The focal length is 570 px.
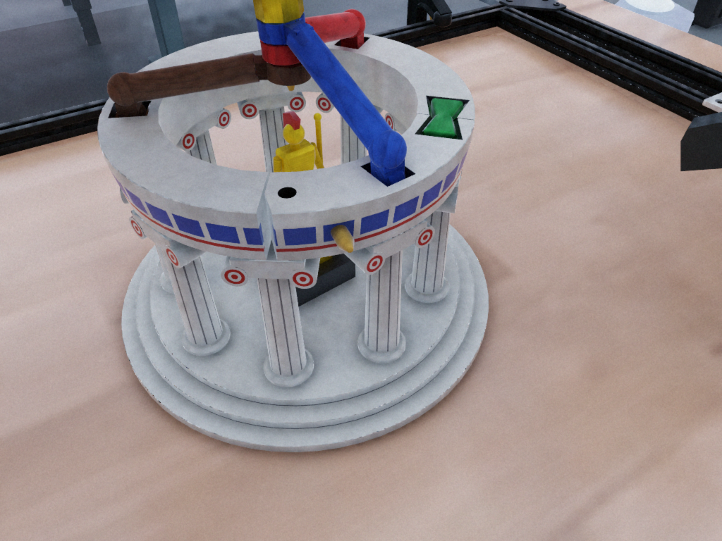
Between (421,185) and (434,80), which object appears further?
(434,80)

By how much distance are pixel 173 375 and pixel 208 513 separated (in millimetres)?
79

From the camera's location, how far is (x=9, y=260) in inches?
15.98

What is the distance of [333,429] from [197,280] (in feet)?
0.341

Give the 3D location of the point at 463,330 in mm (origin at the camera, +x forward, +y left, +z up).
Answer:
(341, -61, -35)

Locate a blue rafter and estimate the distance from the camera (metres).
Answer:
(384, 158), 0.229 metres

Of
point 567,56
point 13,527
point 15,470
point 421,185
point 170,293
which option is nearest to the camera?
point 421,185

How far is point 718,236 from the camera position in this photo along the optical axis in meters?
0.422

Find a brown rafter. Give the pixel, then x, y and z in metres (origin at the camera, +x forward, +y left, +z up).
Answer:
[231, 68], at (0.267, 0.060, 0.094)

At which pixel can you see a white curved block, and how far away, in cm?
[295,212], 22.1 cm

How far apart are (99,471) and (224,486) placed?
6.5 centimetres

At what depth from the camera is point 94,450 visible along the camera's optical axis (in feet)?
0.985

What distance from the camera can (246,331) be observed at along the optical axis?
1.092 ft

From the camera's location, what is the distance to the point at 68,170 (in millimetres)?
487

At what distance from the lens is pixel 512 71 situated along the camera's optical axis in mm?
621

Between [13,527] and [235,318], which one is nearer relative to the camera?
[13,527]

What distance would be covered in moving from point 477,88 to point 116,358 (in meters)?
0.438

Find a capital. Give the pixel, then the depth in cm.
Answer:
[423, 237], 26.7 cm

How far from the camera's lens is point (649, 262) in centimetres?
40.2

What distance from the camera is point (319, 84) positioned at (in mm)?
244

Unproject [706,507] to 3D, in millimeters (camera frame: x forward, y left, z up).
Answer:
(277, -167, -115)

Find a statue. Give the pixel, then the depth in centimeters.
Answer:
(295, 133), 29.5 centimeters

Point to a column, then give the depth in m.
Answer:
(380, 300), 0.286 m
